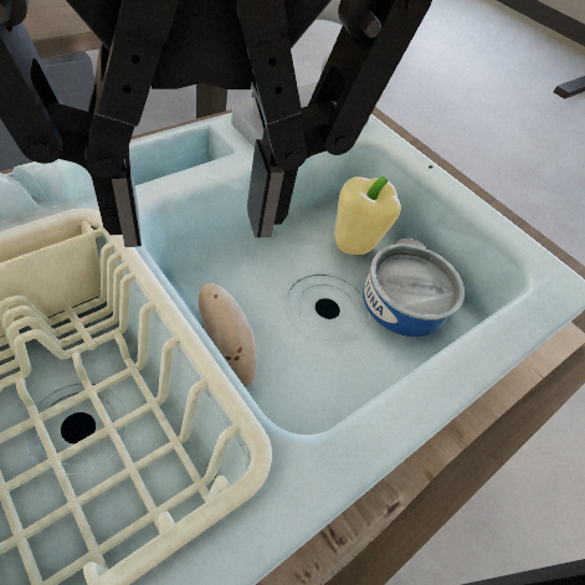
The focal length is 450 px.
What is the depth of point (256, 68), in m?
0.13
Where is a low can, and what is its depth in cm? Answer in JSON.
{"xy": [396, 323], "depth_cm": 30.3}
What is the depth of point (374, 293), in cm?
30.6
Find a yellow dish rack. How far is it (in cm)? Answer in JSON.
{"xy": [45, 282], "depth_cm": 24.8}
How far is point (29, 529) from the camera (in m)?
0.20
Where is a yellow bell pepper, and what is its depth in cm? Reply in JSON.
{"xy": [365, 196], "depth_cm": 31.4}
